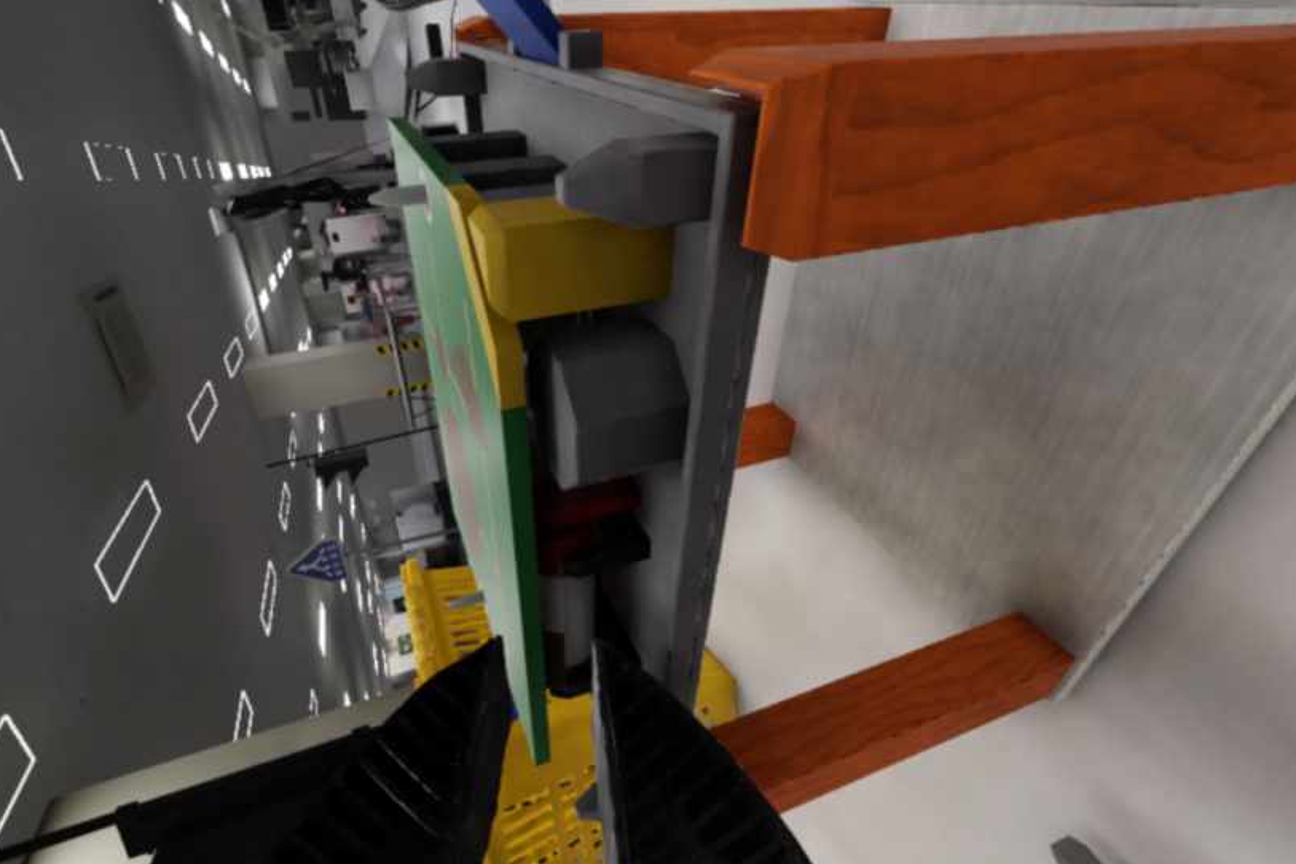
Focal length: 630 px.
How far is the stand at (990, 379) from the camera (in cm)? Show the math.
Physical size ≈ 19.0 cm
Opposite edges: (973, 1), (1006, 714)
Size in pixels = √((1006 - 973)² + (714 - 1)²) = 714 px
Distance = focal length × physical size / size in pixels = 630 × 19.0 / 714 = 16.8 cm
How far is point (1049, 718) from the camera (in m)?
0.198
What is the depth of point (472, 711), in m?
0.101
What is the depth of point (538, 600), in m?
0.120
